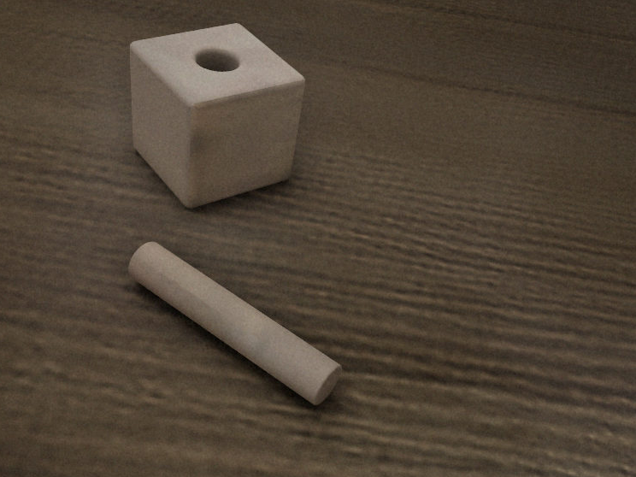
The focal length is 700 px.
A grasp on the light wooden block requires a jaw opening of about 4.3 centimetres.
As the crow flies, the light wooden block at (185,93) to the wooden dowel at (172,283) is 4.1 centimetres.
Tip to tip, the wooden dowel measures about 4.9 centimetres.
